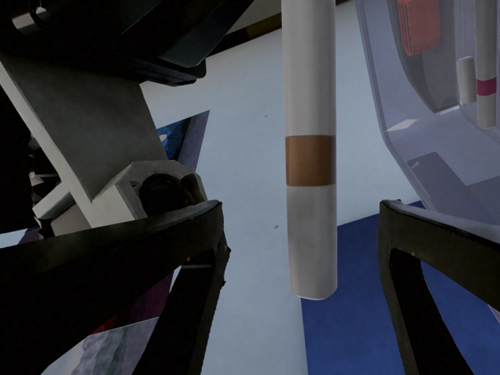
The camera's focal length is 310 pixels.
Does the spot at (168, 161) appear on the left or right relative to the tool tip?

left

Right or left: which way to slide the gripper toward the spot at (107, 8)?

Hmm, left.

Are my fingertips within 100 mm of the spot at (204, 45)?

yep

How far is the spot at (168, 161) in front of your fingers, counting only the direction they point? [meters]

0.033 m more.

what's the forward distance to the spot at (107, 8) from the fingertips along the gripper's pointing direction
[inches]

0.9 in forward.

